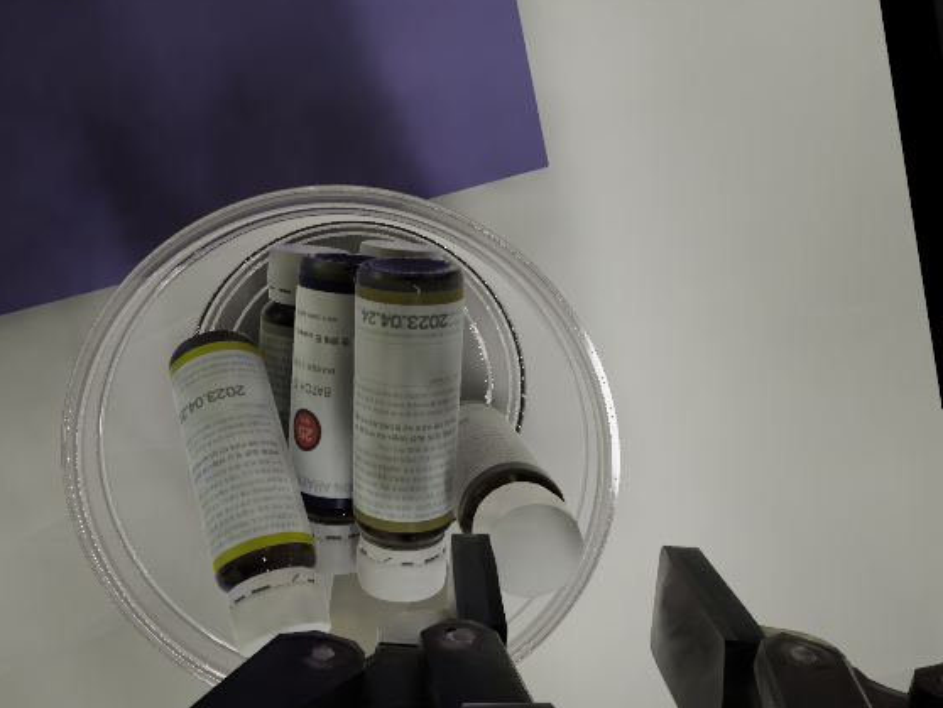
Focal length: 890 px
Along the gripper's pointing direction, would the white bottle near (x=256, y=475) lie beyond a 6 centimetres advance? No
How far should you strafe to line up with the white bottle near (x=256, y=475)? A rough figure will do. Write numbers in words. Six centimetres left
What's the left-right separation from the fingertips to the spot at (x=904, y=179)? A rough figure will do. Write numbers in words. Ten centimetres right
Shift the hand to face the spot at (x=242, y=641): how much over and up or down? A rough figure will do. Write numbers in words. Seven centimetres left and two centimetres down
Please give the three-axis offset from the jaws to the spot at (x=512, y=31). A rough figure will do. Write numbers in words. Zero centimetres left, eleven centimetres up and nine centimetres forward
